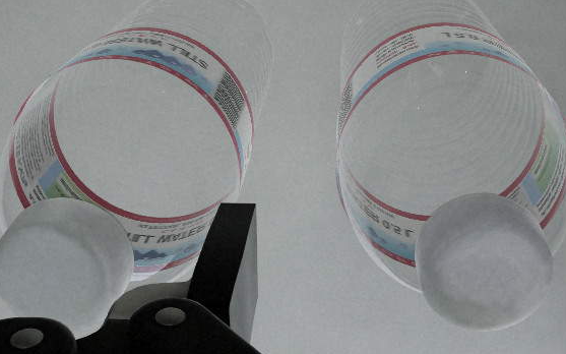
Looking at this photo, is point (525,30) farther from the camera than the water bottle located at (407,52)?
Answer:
yes
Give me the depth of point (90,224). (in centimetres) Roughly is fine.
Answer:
17 centimetres
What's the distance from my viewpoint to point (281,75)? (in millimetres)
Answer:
350 millimetres
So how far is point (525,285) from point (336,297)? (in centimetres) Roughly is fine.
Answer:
24 centimetres
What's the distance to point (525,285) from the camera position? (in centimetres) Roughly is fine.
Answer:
16 centimetres
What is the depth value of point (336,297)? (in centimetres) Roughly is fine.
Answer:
39 centimetres
